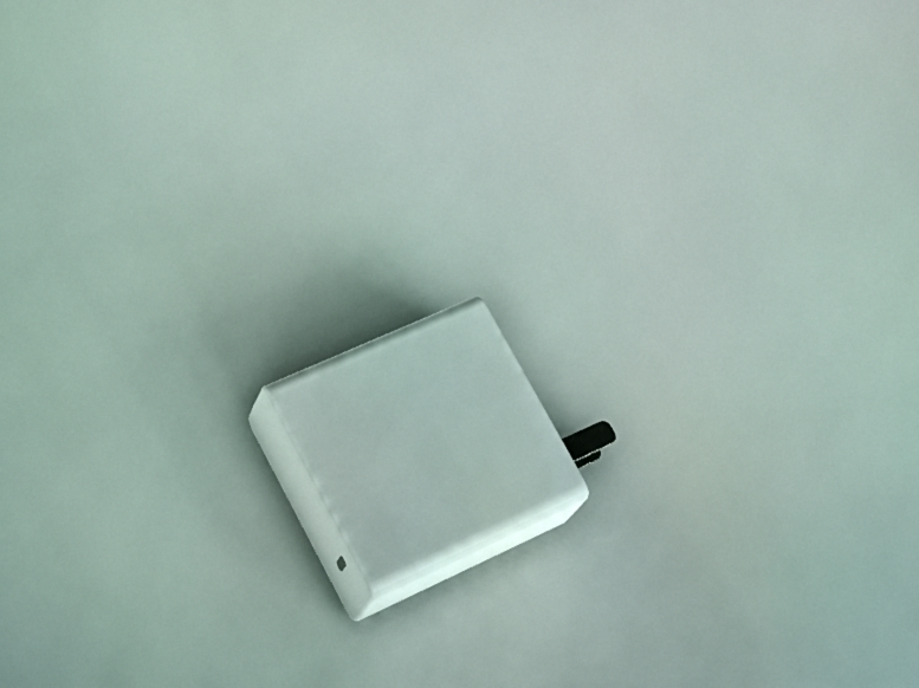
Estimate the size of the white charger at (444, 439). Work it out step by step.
True span ≈ 6.6 cm
Opposite edges: (294, 511), (537, 396)
Span in pixels = √((537 - 294)² + (511 - 396)²) = 269 px
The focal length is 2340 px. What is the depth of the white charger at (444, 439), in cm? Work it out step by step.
Depth = focal length × true span / span in pixels = 2340 × 6.6 / 269 = 57.4 cm
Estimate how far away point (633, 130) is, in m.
0.643
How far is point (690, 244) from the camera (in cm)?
63.3
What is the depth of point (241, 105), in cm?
61.9
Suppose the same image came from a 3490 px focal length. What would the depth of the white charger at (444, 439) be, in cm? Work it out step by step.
Depth = focal length × true span / span in pixels = 3490 × 6.6 / 269 = 85.6 cm
